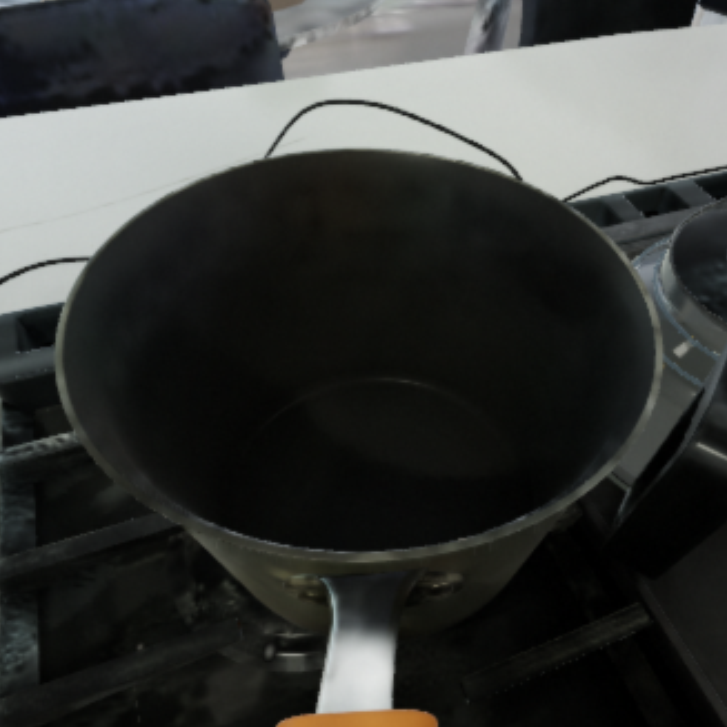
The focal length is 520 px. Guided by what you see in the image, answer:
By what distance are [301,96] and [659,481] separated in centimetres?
57.4

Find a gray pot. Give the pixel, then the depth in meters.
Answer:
(463, 381), 0.268 meters

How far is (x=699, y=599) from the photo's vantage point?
0.641 ft

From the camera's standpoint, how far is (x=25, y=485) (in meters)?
0.28

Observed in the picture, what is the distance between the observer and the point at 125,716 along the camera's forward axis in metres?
0.22

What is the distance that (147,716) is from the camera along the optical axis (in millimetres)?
220

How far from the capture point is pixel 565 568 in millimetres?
228

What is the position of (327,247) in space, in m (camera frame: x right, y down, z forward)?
(-0.012, -0.041, 0.243)

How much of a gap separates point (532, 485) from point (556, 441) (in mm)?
33

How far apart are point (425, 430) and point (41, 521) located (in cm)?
20.0

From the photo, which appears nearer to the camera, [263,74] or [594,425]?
[594,425]

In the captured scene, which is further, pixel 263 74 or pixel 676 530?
pixel 263 74

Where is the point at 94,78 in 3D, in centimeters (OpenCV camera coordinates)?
(-30.8, -30.7, 77.7)

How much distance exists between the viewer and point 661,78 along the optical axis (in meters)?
0.65

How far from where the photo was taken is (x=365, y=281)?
254mm

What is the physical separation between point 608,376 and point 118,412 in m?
0.15

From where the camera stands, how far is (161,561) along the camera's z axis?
277 mm
